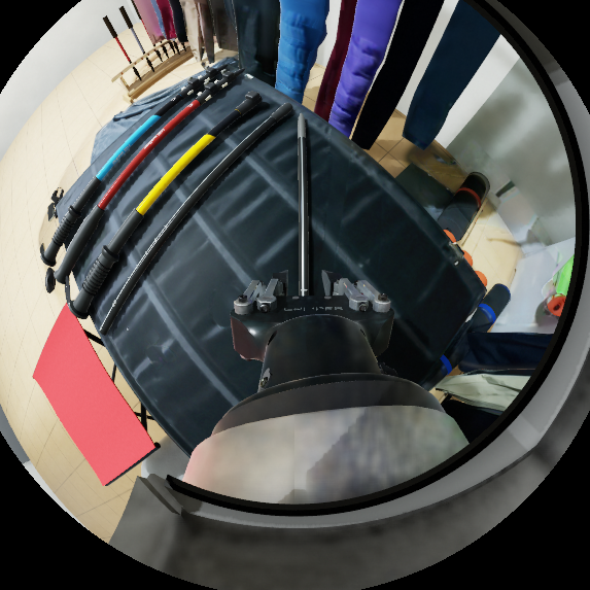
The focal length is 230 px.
What's the range from the camera to the red trekking pole at column 88, row 223? [millimetres]
It's roughly 296mm from the lens.
Is the target, the red trekking pole at column 88, row 223, left or right of where the fingers are?
Left, no doubt.
Distance the end effector must still advance to come level with pixel column 173, row 334? [millimetres]
Looks like 24mm.
how far is pixel column 366, row 278 in front of gripper along the direction its pointing
[millimetres]
Something like 60mm.
Give me the in-plane correction for aiming the gripper at pixel column 366, row 278. [millimetres]
87mm right and 27mm down, roughly.
How far to go forward till I'm level with pixel column 218, row 182? [millimetres]
Estimated 121mm.
What left-right shift would put the TCP in line with pixel column 173, row 334? [millimetres]
For pixel column 173, row 334: 181mm left.
lateral offset of pixel column 218, row 182 from the gripper fingers? [millimetres]
Estimate: 128mm left.
